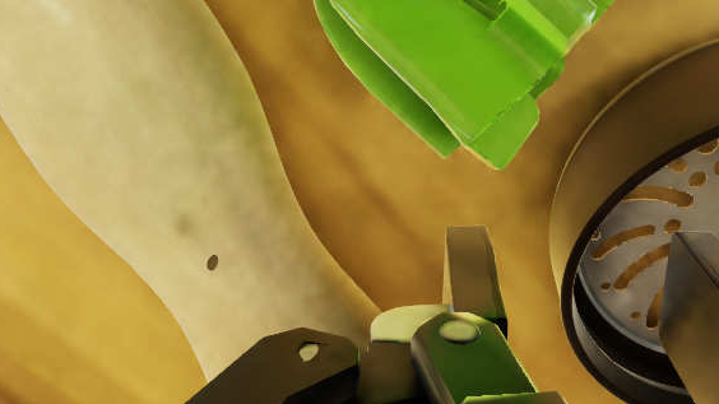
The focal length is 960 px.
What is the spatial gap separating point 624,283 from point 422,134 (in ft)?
0.27

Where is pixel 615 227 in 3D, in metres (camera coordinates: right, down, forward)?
(0.052, 0.005, 0.194)

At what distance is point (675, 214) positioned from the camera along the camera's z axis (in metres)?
0.19

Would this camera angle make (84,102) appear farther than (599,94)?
No

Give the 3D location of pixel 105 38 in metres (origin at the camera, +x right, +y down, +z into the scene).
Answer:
(-0.036, -0.023, 0.138)

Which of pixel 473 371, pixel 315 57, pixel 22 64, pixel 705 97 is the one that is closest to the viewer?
pixel 473 371

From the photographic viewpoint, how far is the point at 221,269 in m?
0.16

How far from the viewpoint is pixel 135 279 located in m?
0.20

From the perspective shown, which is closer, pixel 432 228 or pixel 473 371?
pixel 473 371

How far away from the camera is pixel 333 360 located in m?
0.12

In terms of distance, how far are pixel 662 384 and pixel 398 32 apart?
0.12 meters

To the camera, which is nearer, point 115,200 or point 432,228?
point 115,200

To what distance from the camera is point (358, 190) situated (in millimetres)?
195

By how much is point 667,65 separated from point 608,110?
1.3 centimetres

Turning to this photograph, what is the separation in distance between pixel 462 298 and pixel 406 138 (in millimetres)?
57

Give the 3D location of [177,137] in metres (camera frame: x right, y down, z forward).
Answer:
(-0.027, -0.010, 0.145)

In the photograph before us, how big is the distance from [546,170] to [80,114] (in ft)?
0.31

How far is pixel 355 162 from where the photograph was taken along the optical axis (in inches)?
7.54

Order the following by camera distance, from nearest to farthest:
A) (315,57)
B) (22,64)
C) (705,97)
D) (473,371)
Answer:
(473,371) < (22,64) < (705,97) < (315,57)

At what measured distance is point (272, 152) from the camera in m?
0.16

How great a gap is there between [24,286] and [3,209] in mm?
19

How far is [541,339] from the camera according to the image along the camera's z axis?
0.21 metres

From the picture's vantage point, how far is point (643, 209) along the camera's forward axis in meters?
0.19
